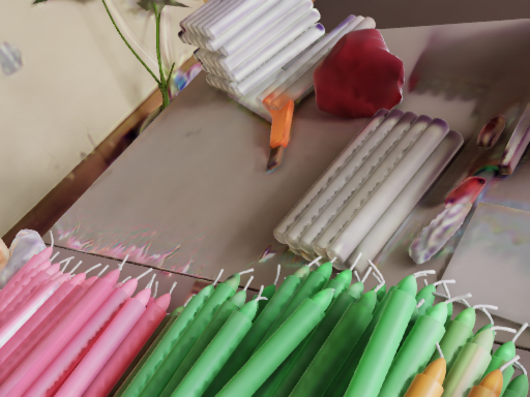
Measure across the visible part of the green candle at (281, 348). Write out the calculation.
Real size ≈ 2.2 cm
Endpoints: (269, 338), (288, 355)
Size in the image = √((288 - 269)² + (355 - 338)²) = 25 px
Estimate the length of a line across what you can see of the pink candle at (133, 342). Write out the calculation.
Real size ≈ 2.2 cm
Endpoints: (125, 337), (141, 348)
Size in the image = √((141 - 125)² + (348 - 337)²) = 19 px
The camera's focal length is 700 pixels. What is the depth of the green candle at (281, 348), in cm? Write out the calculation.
Depth = focal length × real size / size in the image = 700 × 2.2 / 25 = 61.6 cm
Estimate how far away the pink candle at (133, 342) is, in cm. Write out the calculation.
Depth = focal length × real size / size in the image = 700 × 2.2 / 19 = 81.1 cm
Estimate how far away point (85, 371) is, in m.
0.755
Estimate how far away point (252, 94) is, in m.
1.202
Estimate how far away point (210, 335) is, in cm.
70.4
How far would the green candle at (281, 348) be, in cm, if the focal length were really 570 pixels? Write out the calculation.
Depth = focal length × real size / size in the image = 570 × 2.2 / 25 = 50.2 cm
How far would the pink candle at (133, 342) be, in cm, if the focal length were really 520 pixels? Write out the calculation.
Depth = focal length × real size / size in the image = 520 × 2.2 / 19 = 60.2 cm
